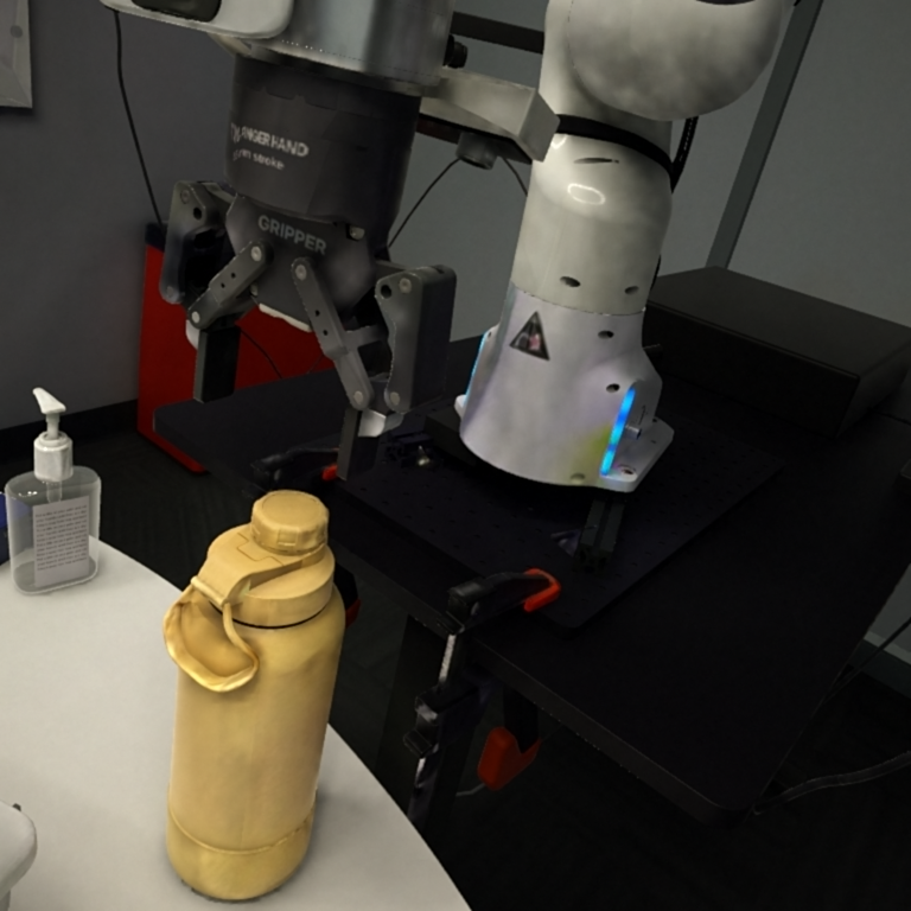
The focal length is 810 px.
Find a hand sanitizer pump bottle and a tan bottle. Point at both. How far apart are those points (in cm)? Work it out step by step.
Hand sanitizer pump bottle: at (45, 558), depth ≈ 69.0 cm
Tan bottle: at (242, 736), depth ≈ 43.7 cm
Difference in the image plane ≈ 24.3 cm
Depth difference = 69.0 - 43.7 = 25.3 cm
Distance = √(difference in the image plane² + depth difference²) = √(24.3² + 25.3²) = 35.1 cm
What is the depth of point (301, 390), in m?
0.855
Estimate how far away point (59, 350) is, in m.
2.130
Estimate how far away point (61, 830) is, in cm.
52.3
